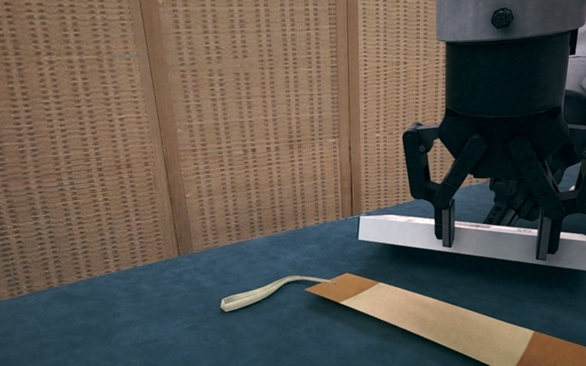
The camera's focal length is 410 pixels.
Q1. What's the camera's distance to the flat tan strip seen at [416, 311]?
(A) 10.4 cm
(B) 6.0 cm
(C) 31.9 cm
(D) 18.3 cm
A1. (C) 31.9 cm

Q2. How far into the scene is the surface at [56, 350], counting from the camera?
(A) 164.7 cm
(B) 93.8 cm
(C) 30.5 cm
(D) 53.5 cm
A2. (C) 30.5 cm

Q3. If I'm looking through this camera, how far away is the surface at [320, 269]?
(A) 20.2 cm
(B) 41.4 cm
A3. (B) 41.4 cm

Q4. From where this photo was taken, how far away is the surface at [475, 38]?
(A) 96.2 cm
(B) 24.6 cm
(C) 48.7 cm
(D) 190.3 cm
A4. (B) 24.6 cm

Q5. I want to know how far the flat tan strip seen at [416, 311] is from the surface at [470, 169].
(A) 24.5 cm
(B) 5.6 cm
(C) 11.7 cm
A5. (C) 11.7 cm

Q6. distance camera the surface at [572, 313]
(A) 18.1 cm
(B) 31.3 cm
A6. (B) 31.3 cm

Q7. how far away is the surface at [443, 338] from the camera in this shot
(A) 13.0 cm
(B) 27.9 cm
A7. (B) 27.9 cm

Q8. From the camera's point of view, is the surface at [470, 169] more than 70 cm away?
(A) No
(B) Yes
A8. (A) No

